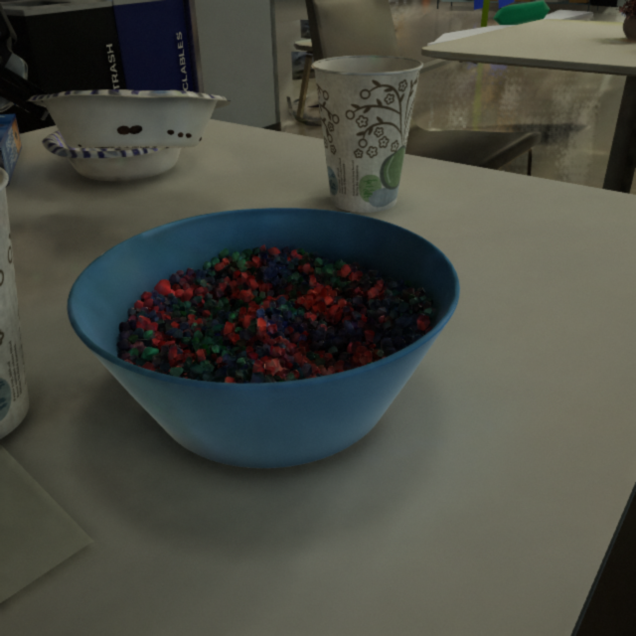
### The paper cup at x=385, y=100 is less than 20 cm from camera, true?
Nope.

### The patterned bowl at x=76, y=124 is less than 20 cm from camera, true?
Nope.

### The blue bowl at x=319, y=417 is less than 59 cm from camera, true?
Yep.

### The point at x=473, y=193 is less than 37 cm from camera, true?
Nope.

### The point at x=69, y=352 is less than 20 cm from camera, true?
Nope.

